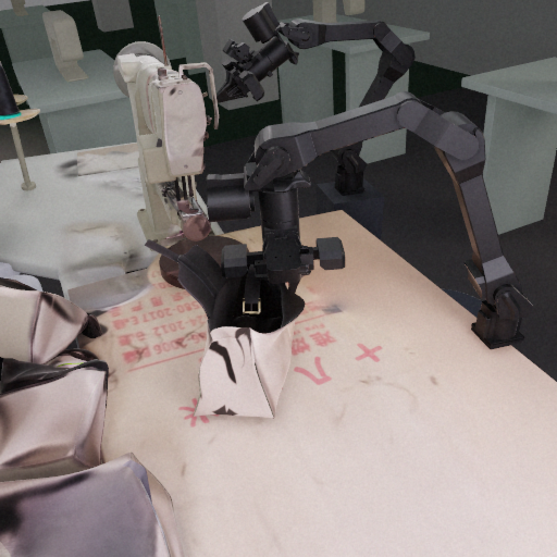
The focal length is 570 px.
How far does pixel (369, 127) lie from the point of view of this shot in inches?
30.0

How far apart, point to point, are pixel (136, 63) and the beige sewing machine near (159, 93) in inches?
12.4

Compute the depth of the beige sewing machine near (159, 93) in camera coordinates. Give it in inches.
37.3

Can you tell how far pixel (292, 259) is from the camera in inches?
31.6

